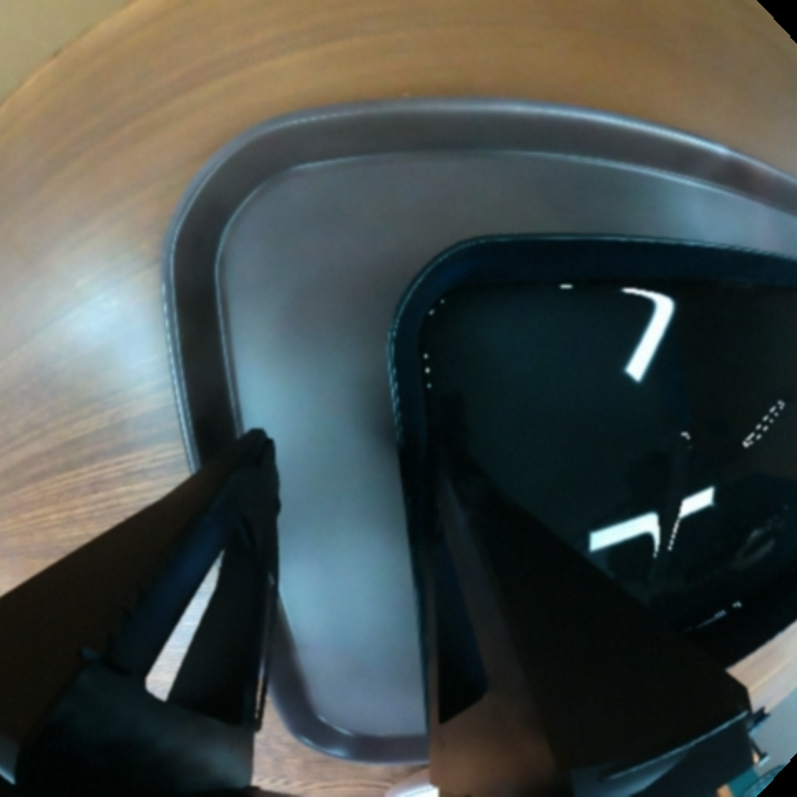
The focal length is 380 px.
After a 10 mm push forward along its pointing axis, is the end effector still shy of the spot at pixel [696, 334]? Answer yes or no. yes
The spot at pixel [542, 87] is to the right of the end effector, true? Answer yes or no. yes
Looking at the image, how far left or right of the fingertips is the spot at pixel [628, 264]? right by 74 mm
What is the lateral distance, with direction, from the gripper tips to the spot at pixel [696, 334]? right by 119 mm
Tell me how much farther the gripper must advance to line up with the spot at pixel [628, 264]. approximately 25 mm
